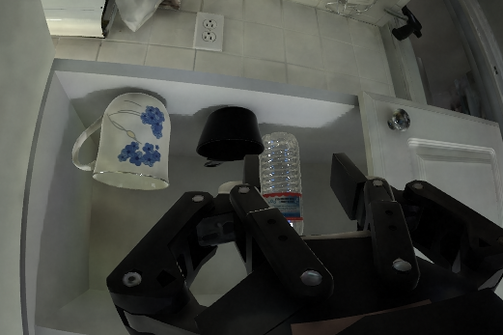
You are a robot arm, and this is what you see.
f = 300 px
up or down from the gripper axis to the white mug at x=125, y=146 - down
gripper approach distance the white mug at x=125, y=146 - 120 millimetres
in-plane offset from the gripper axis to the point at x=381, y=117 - 144 millimetres right, 23 millimetres down
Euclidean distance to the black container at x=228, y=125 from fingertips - 193 millimetres
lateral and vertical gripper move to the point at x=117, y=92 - 177 millimetres left, 14 millimetres up
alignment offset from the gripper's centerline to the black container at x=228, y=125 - 46 millimetres left, 32 millimetres down
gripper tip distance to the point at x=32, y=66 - 234 millimetres
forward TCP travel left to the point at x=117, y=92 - 178 millimetres
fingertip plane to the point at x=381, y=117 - 181 millimetres
